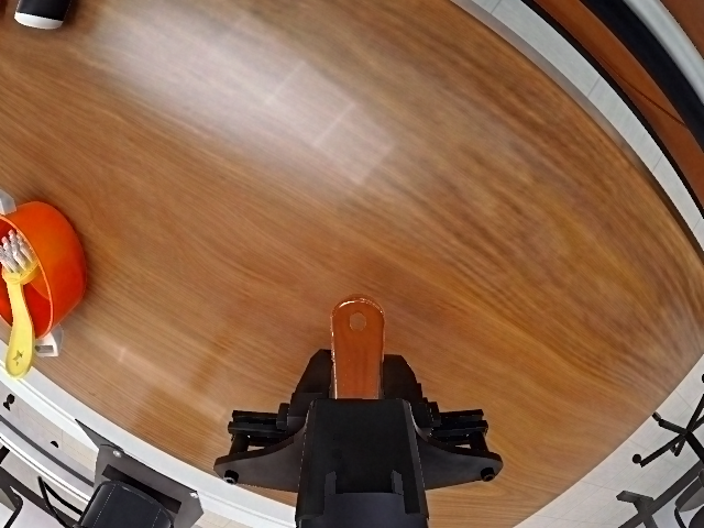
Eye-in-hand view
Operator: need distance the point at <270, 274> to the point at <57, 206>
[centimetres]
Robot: I'd say 15.4 centimetres.
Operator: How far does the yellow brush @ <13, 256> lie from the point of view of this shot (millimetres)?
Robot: That's 155 millimetres.
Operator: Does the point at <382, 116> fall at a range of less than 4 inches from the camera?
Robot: no
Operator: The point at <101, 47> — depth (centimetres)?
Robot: Maybe 14.6 centimetres.
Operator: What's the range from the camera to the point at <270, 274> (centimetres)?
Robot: 19.8 centimetres, roughly.
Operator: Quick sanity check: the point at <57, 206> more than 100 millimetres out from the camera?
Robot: yes
